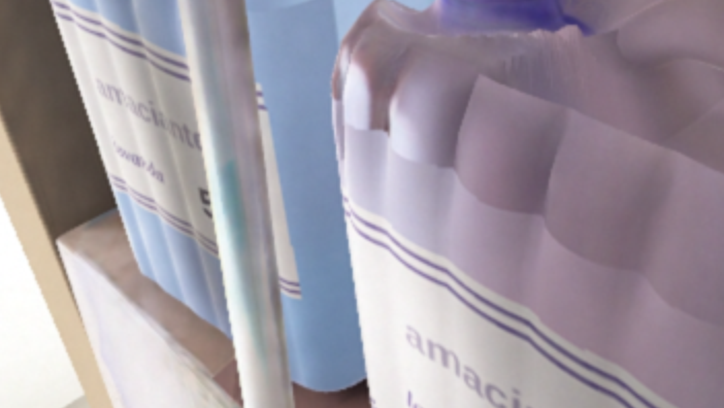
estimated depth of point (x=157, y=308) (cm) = 54.0
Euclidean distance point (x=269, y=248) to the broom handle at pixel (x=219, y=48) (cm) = 8.4
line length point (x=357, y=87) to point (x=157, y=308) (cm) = 31.6
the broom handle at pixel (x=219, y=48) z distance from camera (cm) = 29.9
